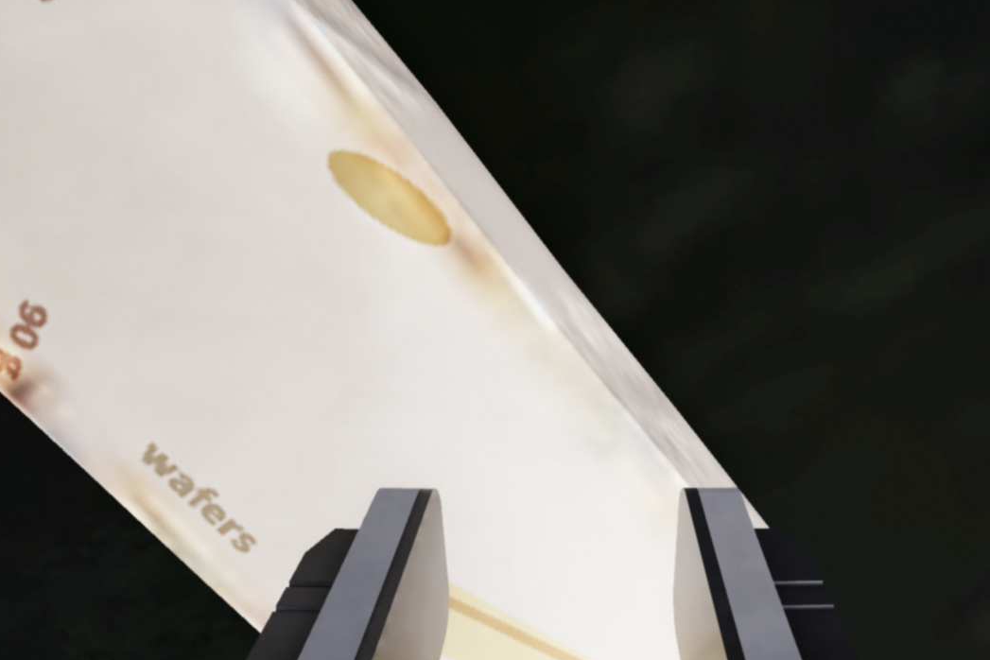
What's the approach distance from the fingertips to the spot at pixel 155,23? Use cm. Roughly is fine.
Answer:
Around 6 cm.
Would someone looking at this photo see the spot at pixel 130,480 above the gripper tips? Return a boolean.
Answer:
True.
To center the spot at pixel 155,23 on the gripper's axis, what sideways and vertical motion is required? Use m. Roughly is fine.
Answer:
Left 0.06 m, then up 0.06 m.
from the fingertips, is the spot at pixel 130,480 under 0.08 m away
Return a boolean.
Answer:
False
